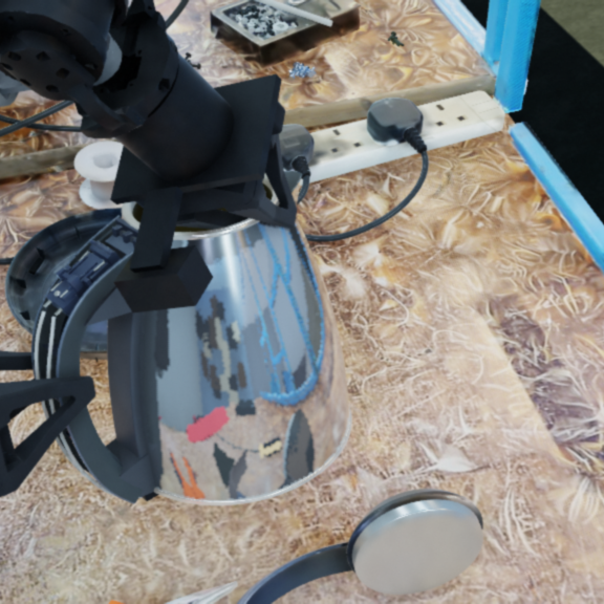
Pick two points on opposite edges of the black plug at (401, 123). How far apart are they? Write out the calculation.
Physical size: about 5.3 cm
Edges: (367, 116), (422, 128)
Size in the image = sqrt((422 - 367)^2 + (128 - 116)^2) = 56 px
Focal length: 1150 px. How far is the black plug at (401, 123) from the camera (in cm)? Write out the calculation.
Depth = focal length * physical size / size in the image = 1150 * 5.3 / 56 = 108.8 cm
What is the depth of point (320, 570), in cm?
77.8
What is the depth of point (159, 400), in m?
0.727
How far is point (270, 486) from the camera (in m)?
0.756
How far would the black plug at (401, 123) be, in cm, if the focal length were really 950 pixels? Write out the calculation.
Depth = focal length * physical size / size in the image = 950 * 5.3 / 56 = 89.9 cm
